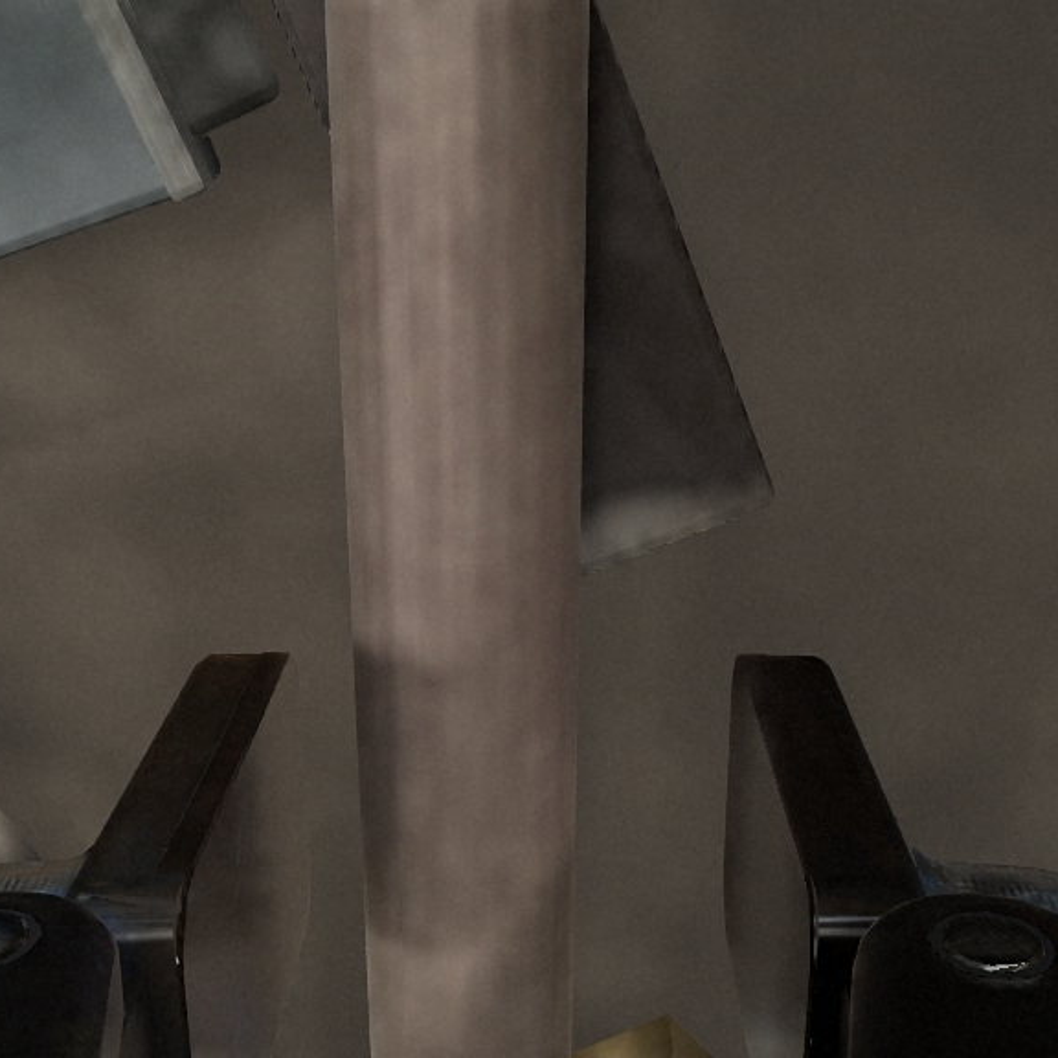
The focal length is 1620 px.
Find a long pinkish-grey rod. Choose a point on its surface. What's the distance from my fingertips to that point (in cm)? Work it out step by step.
Where the fingertips would meet: at (515, 773), depth ≈ 12.0 cm
Long pinkish-grey rod: at (493, 627), depth ≈ 10.6 cm
Ahead = object depth − fingertip depth = 10.6 − 12.0 = -1.4 cm
Right of the fingertips ≈ -0.1 cm
Down from the fingertips ≈ -1.2 cm
Distance = √(ahead² + right² + down²) = √((-1.4)² + (-0.1)² + (-1.2)²) = 1.8 cm
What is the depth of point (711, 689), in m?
0.15
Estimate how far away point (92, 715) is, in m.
0.15
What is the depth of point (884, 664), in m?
0.15
